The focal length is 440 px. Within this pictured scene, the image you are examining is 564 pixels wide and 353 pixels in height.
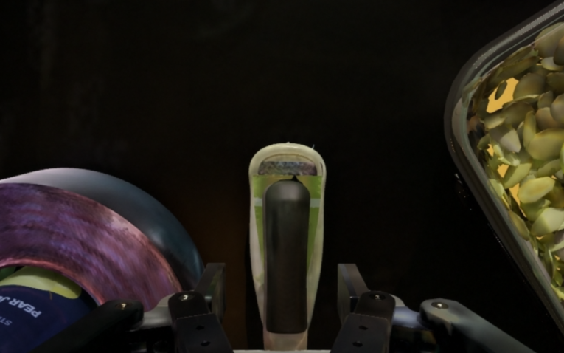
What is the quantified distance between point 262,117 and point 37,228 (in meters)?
0.121

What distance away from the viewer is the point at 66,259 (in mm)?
204

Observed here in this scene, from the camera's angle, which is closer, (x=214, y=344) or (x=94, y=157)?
(x=214, y=344)

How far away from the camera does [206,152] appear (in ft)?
0.795

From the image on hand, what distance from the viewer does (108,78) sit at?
0.776ft

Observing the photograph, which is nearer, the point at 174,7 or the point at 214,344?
the point at 214,344

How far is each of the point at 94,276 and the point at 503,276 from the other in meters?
0.219

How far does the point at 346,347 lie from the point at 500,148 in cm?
12.9

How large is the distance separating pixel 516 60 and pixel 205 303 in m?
0.158

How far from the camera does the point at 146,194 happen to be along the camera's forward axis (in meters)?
0.242

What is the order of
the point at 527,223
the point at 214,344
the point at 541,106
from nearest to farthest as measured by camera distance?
the point at 214,344, the point at 541,106, the point at 527,223

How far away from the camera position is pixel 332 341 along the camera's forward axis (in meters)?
0.259

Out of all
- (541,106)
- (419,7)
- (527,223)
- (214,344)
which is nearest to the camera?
(214,344)

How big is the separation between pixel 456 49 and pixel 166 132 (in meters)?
0.161

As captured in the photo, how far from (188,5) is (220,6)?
0.054 feet

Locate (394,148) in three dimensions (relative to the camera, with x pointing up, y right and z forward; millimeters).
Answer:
(16, 61, 241)

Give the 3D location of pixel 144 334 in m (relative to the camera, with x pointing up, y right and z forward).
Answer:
(-0.049, -0.043, 0.136)

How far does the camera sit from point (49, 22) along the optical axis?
0.232 m

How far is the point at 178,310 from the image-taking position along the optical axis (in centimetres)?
13.5

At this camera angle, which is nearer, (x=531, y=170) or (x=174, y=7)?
(x=531, y=170)

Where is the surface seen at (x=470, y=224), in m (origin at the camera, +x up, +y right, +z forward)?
(-0.027, 0.106, 0.247)

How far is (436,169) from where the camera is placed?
9.54 inches

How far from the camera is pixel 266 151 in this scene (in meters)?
0.214
